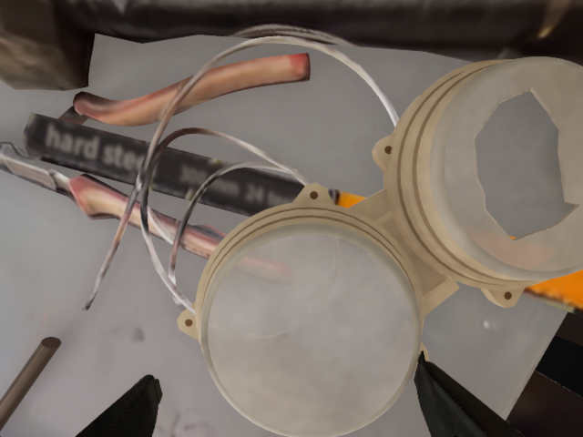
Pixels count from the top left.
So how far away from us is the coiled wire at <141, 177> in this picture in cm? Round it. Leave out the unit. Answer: 11
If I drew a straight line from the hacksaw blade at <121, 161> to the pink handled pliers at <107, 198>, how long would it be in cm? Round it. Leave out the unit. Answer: 2
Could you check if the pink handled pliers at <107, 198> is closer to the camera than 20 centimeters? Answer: Yes
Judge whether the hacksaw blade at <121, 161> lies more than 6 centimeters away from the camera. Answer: Yes
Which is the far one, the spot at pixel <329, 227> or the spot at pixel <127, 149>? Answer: spot at pixel <127, 149>
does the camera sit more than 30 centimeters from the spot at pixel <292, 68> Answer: No
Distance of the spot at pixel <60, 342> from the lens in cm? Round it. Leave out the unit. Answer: 12
